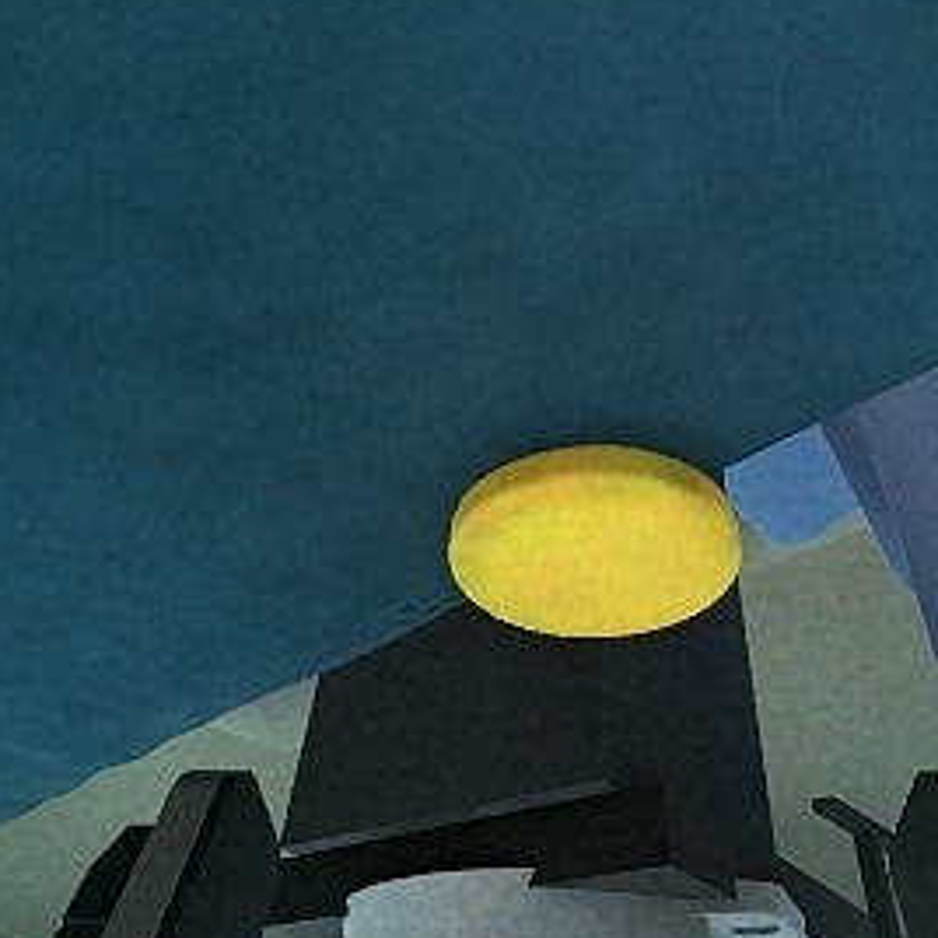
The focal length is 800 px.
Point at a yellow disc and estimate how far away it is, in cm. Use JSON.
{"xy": [596, 575], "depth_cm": 13.5}
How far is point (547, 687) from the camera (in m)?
0.267
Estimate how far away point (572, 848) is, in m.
0.240
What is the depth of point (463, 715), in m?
0.281
